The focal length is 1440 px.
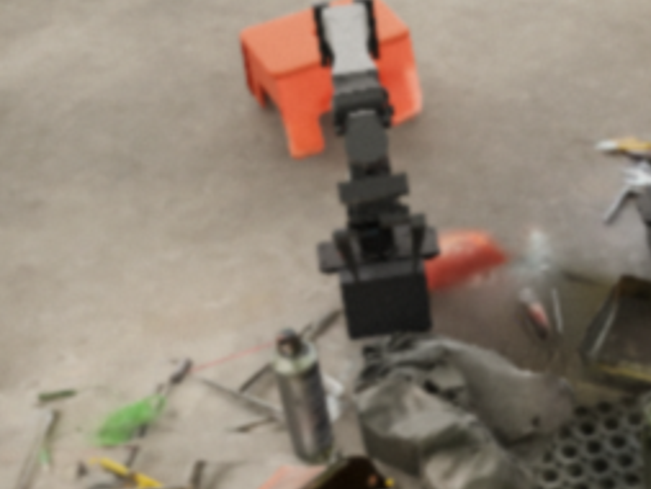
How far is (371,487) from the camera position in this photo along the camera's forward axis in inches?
77.10

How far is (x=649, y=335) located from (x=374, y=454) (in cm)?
49.2

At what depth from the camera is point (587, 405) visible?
2.195 meters

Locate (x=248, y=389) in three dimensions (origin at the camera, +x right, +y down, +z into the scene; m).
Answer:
(-0.121, 0.232, 2.334)

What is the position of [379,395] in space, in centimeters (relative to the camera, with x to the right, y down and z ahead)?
(8.2, 22.7, 218.1)

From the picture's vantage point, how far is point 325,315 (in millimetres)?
2445

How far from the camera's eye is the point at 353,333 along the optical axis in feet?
7.847

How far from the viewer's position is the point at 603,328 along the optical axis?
7.603ft

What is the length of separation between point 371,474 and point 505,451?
251mm

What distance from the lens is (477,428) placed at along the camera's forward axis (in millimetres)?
2085

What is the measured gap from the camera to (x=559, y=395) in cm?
215.2

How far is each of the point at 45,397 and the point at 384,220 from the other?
76.7 centimetres

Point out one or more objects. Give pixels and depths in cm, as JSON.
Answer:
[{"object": "grey perforated mat", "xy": [590, 479], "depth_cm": 209.2}]

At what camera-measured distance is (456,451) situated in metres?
2.083

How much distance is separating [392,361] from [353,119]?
0.515m
